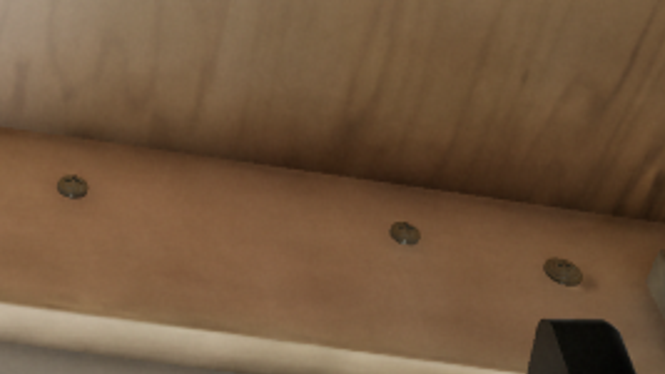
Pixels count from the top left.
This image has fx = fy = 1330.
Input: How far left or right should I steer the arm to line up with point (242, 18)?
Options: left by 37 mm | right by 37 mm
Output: right by 37 mm
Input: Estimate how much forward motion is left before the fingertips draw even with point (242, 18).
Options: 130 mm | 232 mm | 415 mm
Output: 232 mm
